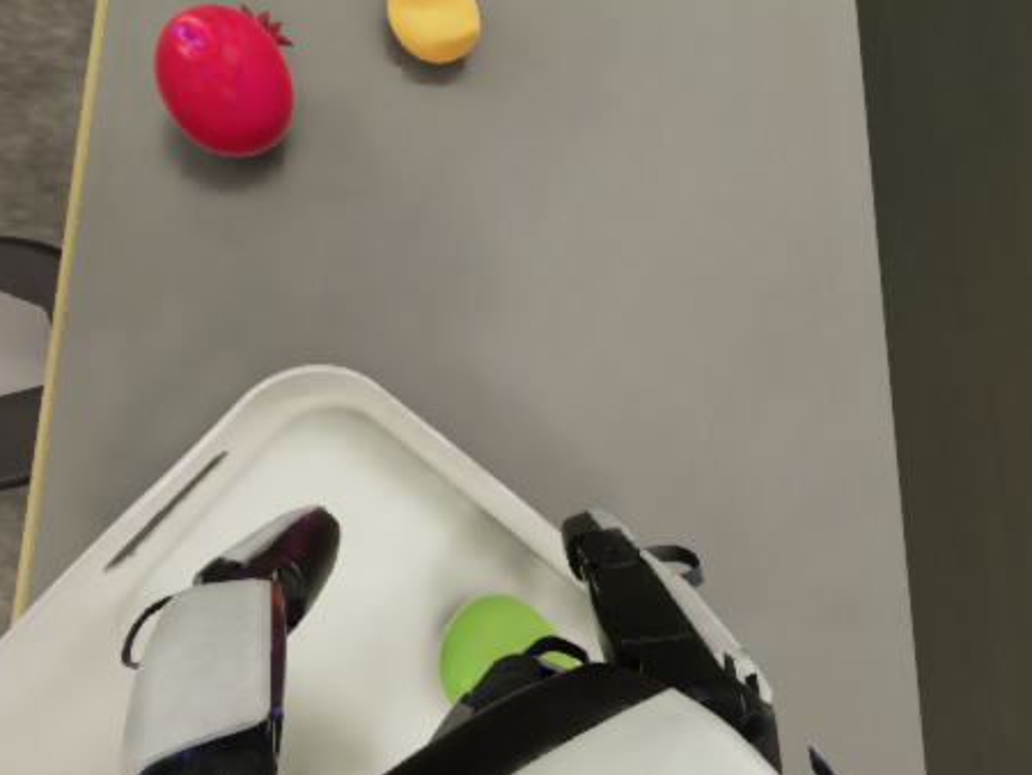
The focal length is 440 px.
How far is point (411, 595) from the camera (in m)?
0.285
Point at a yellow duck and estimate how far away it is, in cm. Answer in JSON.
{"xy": [448, 10], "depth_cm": 29.9}
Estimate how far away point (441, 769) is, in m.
0.064
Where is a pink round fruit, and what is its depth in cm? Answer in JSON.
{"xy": [253, 95], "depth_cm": 24.7}
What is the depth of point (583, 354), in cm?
32.7
